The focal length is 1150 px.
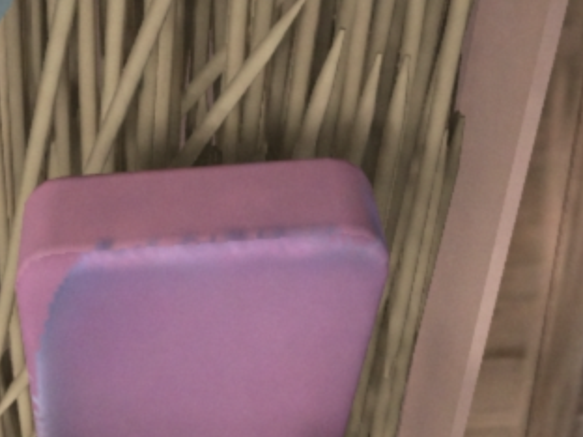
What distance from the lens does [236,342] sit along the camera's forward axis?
88mm

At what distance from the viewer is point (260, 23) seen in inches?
4.09

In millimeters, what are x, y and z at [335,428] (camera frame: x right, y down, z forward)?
(4, 17, 95)

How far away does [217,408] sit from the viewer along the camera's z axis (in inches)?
3.64

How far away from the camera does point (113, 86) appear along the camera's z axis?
0.106 m

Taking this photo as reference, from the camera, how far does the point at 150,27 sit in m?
0.101

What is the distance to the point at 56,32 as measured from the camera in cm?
10.0

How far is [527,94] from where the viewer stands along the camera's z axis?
0.103 m

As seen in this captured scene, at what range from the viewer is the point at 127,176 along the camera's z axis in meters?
0.089

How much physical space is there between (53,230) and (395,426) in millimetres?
67

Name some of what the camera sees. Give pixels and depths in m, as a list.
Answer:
- pink block [225,331]: 0.088 m

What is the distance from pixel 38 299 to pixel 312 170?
23 millimetres

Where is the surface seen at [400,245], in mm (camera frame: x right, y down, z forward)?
(11, 3, 121)
